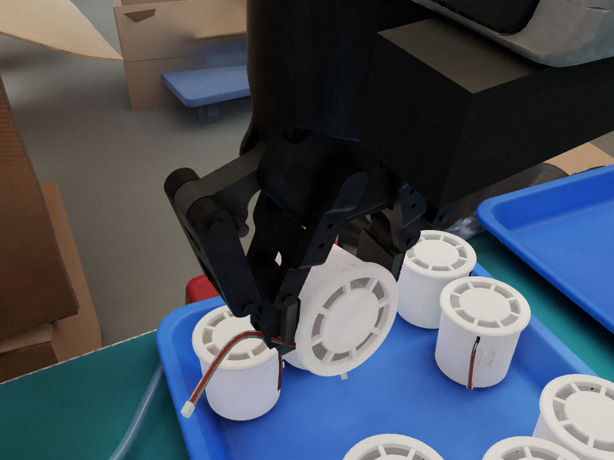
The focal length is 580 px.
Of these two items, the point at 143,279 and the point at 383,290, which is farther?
the point at 143,279

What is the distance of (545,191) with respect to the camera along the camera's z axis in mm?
553

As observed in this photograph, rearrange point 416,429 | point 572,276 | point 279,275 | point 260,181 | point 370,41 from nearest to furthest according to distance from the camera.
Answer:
point 370,41
point 260,181
point 279,275
point 416,429
point 572,276

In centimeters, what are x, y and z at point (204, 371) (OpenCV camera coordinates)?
(-6.4, 8.8, 35.5)

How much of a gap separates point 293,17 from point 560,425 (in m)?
0.26

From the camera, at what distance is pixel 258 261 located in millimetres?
229

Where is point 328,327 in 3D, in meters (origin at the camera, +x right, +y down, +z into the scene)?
(0.009, 0.043, 0.251)

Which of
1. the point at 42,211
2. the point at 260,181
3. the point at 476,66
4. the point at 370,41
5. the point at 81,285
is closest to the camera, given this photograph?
the point at 476,66

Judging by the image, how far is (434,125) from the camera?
0.346ft

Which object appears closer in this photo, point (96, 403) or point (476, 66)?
point (476, 66)

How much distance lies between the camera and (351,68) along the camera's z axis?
5.89 inches

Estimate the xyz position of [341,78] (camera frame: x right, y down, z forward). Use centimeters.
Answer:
(0.9, -4.0, 15.2)

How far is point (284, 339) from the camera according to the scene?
9.76 inches

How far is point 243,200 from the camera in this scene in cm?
18.9

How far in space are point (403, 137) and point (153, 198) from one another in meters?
1.94

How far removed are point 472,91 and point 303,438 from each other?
30.5 centimetres

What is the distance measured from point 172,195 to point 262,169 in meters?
0.03

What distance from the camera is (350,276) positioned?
0.804 feet

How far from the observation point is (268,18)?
15.5cm

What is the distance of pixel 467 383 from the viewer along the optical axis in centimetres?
38.7

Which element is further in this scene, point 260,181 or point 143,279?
point 143,279

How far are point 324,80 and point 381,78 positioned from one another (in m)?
0.04
